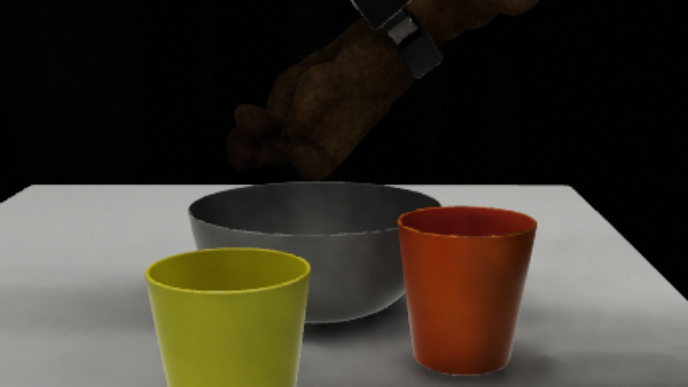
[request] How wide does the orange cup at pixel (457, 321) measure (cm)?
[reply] approximately 6.5 centimetres
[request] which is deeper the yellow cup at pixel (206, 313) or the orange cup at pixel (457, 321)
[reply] the orange cup
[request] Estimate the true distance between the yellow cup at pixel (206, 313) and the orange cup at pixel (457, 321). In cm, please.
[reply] approximately 16.4 centimetres
